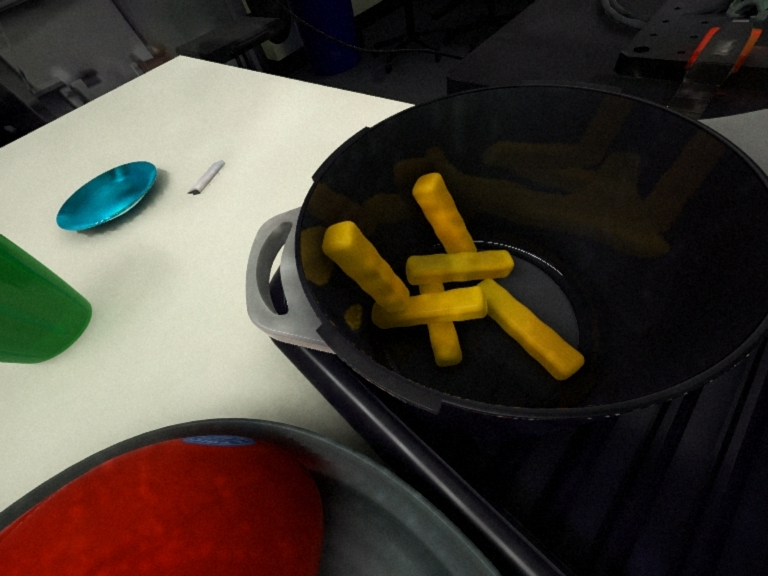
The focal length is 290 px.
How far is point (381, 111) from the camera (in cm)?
28.6
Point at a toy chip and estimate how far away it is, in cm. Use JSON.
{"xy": [471, 269], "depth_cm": 14.0}
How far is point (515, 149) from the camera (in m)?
0.121
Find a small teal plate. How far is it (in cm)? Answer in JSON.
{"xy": [121, 182], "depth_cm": 29.7}
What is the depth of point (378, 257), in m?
0.112
